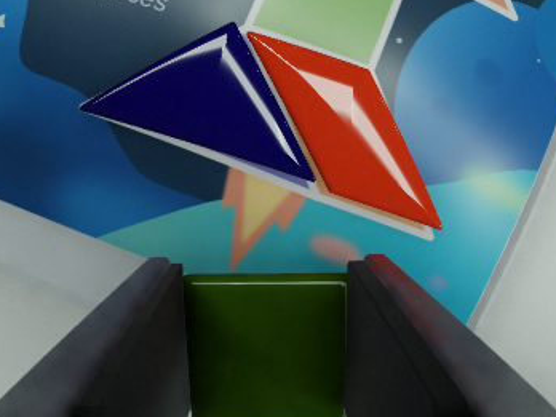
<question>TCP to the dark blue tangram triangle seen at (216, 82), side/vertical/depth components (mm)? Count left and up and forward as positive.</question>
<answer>(11, 48, 28)</answer>
